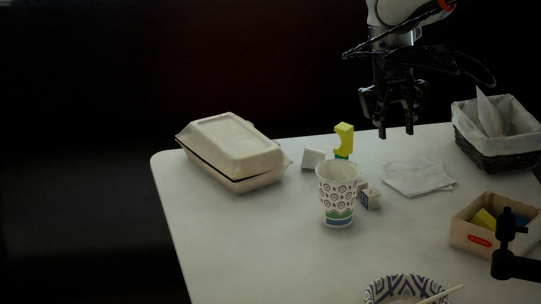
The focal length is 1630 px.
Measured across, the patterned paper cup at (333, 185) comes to 0.07 metres.
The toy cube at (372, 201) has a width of 0.04 metres.
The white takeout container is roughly 0.14 metres across.
